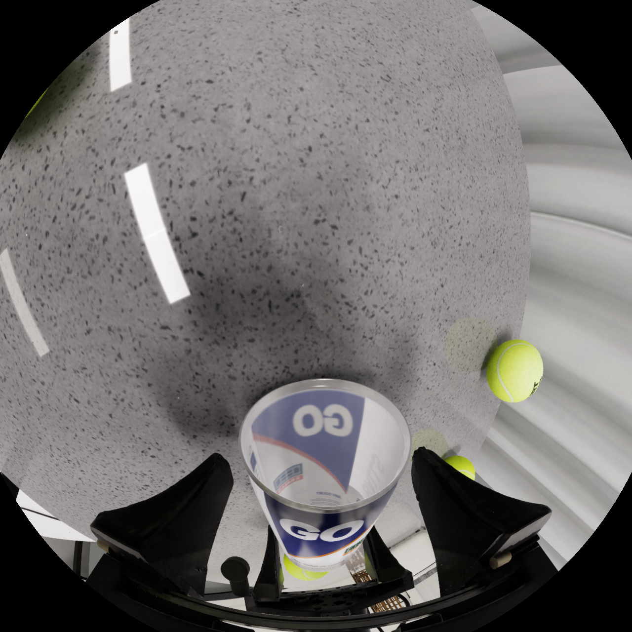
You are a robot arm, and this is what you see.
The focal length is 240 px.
which one is more distant point (x=326, y=319) or the tennis ball can at (x=322, y=468)
tennis ball can at (x=322, y=468)
which one is more distant the yellow tennis ball at (x=507, y=366) or point (x=225, y=169)
yellow tennis ball at (x=507, y=366)
which one is more distant point (x=419, y=267) or point (x=525, y=255)
point (x=525, y=255)
which one is more distant point (x=361, y=74) or point (x=533, y=389)
point (x=533, y=389)
I need the actual distance from the yellow tennis ball at (x=507, y=366) to the tennis ball can at (x=322, y=468), not the on-screen one. Report lengths in centimetres. Digits only.
19.1
Along the viewing direction, how far away is point (x=493, y=296)? Report lengths in centimetres. Digits only.
17.9
